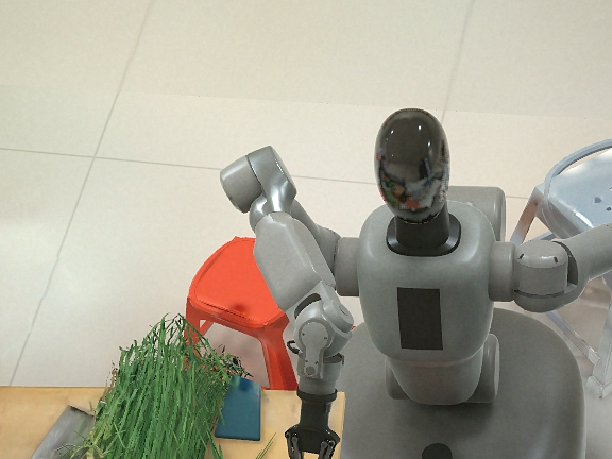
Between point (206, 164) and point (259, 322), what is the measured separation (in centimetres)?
81.9

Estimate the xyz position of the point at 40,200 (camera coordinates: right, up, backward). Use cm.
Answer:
(-62.7, 6.9, -601.1)

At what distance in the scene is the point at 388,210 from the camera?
4760mm

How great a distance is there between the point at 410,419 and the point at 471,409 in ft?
0.406

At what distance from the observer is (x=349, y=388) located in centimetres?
520.8

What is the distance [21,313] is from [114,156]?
51.0cm

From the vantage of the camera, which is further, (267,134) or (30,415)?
(267,134)

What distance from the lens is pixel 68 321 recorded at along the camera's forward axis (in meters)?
5.752

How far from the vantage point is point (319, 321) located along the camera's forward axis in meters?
4.231

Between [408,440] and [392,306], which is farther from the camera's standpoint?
[408,440]

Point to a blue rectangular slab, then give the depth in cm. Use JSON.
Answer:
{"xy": [240, 423], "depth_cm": 449.5}

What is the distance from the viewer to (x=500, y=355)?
5219mm

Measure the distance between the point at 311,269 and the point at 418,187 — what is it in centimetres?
26.1

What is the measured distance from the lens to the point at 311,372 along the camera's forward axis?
4.249m

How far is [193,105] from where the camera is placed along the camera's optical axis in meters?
6.170

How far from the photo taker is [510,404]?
5132 mm

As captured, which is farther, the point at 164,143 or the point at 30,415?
the point at 164,143

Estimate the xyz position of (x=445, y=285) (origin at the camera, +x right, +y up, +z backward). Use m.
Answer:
(0.256, -0.102, -4.660)

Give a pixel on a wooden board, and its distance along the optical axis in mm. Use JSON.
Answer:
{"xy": [11, 414], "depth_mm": 4575}
